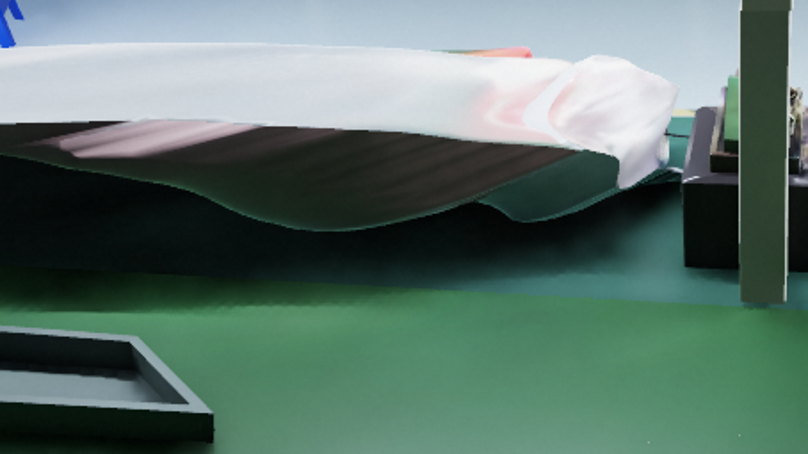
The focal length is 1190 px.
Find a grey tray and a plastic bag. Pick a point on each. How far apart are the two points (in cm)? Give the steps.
Grey tray: at (22, 387), depth ≈ 96.6 cm
Plastic bag: at (613, 161), depth ≈ 107.1 cm
Offset in the image plane ≈ 51.9 cm
Depth offset = 107.1 - 96.6 = 10.5 cm
Straight-line distance = √(offset in the image plane² + depth offset²) = √(51.9² + 10.5²) = 53.0 cm
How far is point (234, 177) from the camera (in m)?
1.050
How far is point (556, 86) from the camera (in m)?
1.132
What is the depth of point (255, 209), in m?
1.087
